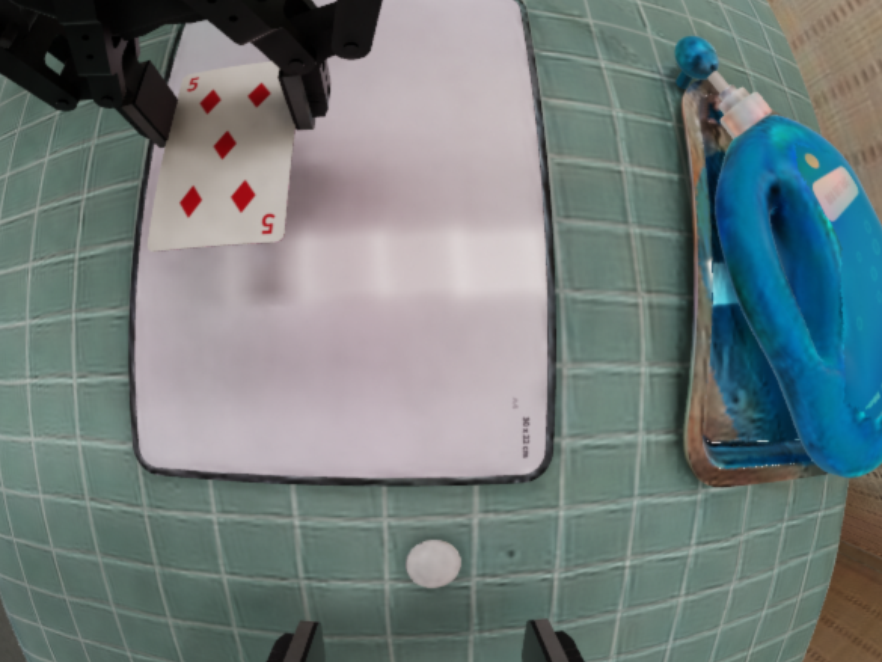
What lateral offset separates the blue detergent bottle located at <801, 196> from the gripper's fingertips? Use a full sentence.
With respect to the gripper tips, the lateral displacement of the blue detergent bottle located at <801, 196> is 0.21 m right.
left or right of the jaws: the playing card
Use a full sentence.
Relative to the gripper, the playing card is on the left.
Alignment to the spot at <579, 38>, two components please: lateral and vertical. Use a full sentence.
The planar move that aligns the end effector with the spot at <579, 38> is 0.10 m right and 0.30 m up.
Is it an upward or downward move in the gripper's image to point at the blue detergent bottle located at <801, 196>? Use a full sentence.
To point straight at the blue detergent bottle located at <801, 196>, the robot's hand shifts in its camera picture up.
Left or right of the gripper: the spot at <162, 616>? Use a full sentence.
Measured against the claw, the spot at <162, 616> lies left.
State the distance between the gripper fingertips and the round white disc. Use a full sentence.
The gap between the jaw tips and the round white disc is about 0.08 m.
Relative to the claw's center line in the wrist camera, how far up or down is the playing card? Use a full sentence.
In the end effector frame, the vertical misalignment between the approach axis and the playing card is 0.20 m up.
